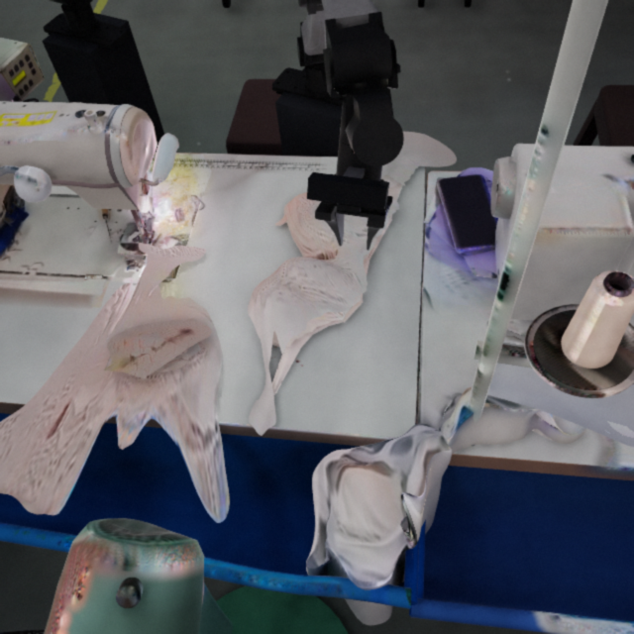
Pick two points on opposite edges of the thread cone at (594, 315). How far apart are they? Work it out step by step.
Physical size ≈ 4.6 cm
Opposite edges: (578, 307), (624, 330)
Size in pixels = √((624 - 578)² + (330 - 307)²) = 51 px
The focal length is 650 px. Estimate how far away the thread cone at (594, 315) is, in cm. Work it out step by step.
Distance from the camera = focal length × physical size / size in pixels = 650 × 4.6 / 51 = 58.6 cm
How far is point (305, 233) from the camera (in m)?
1.015
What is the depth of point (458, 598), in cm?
92.0
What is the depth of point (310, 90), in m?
1.267
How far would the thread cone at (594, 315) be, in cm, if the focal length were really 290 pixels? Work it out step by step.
Distance from the camera = focal length × physical size / size in pixels = 290 × 4.6 / 51 = 26.2 cm
